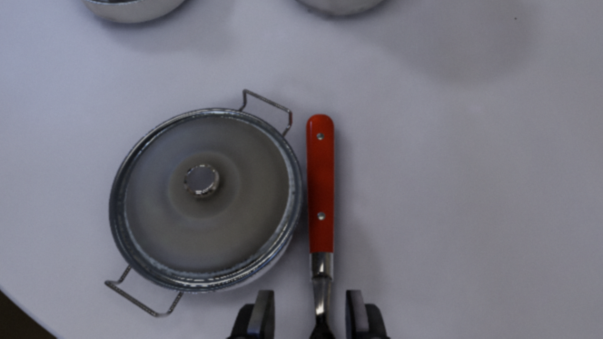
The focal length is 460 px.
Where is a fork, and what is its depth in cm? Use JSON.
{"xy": [321, 251], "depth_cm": 24.9}
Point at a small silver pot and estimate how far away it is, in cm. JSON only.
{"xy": [229, 285], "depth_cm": 21.6}
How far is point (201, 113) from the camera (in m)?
0.258
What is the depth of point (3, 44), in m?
0.329
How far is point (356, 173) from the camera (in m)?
0.282
